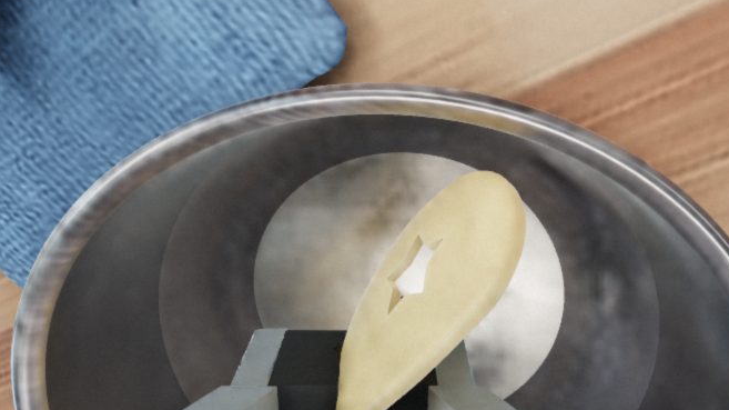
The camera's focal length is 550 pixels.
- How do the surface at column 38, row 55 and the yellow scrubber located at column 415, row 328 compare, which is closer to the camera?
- the yellow scrubber located at column 415, row 328
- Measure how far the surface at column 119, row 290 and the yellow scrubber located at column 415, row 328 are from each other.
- 65 mm
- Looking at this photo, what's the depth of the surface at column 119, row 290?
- 102 mm
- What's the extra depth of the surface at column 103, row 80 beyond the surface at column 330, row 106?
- 46 mm
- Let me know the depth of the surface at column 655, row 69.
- 101 mm
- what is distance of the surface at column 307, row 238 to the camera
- 125 mm
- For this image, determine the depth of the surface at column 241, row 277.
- 131 mm
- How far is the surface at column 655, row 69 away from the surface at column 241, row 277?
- 98 mm
